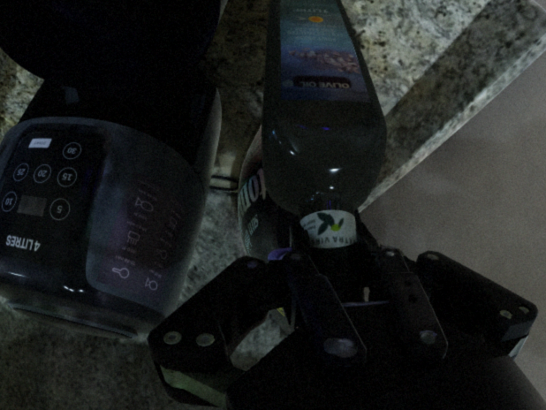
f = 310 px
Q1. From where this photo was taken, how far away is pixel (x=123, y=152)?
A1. 23.1cm.

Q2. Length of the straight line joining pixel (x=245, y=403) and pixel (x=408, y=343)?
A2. 4.5cm.

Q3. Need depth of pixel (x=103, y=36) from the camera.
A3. 25.9cm.

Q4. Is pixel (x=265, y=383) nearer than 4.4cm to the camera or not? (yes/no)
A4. No.

